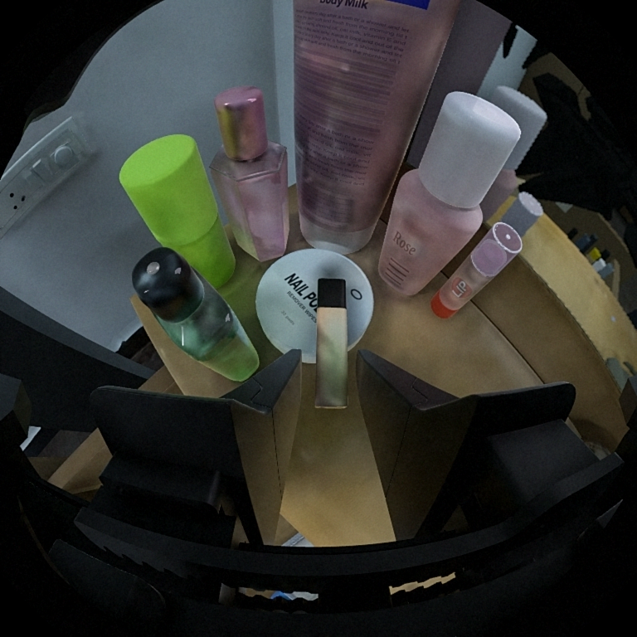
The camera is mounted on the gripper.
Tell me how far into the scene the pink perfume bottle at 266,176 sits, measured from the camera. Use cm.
10.7 centimetres.
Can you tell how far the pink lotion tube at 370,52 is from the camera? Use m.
0.063 metres.
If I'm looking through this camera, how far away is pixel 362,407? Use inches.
3.8 inches.
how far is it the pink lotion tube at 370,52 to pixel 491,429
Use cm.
11.1 centimetres.
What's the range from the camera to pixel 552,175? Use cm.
7.5 centimetres.
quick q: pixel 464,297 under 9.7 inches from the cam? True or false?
True.
